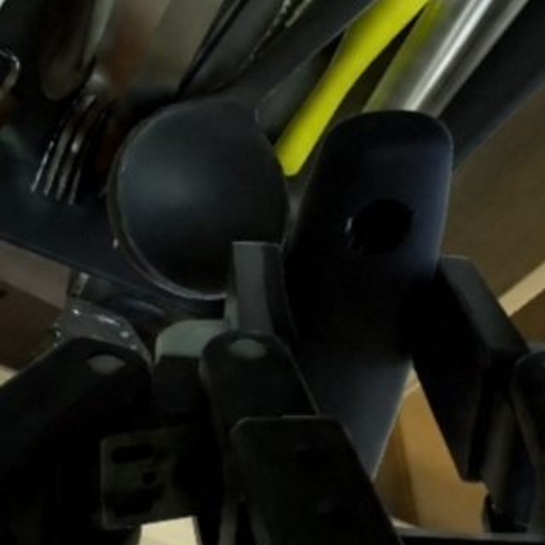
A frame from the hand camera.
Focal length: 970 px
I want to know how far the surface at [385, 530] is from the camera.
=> approx. 8.9 centimetres
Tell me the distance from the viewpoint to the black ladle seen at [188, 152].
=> approx. 42.1 centimetres
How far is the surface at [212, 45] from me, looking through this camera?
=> approx. 39.6 centimetres
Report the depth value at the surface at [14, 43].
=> approx. 38.5 centimetres
